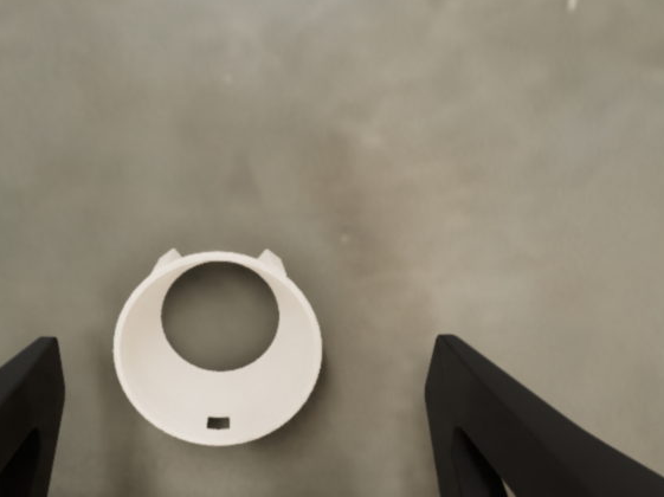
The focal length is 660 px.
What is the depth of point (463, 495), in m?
0.098
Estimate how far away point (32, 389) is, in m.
0.098
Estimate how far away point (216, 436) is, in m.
0.128
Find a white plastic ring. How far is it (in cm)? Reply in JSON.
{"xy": [285, 381], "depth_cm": 13.2}
